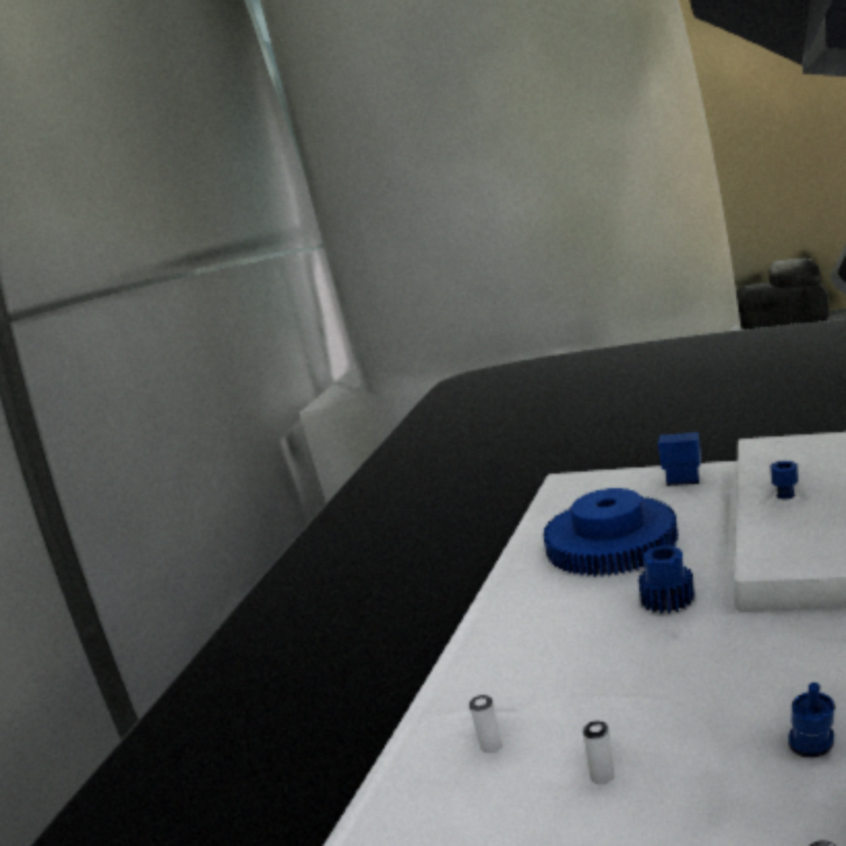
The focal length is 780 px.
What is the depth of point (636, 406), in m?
0.550
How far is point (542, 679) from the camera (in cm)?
27.1
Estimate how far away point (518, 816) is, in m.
0.212
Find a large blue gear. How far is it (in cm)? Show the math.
Position in the image: (590, 538)
Endpoints: (544, 541), (676, 522)
Size in the image = sqrt((676 - 544)^2 + (541 - 522)^2) = 133 px
True size ≈ 6.0 cm
Depth = focal length * true size / size in the image = 780 * 6.0 / 133 = 35.2 cm
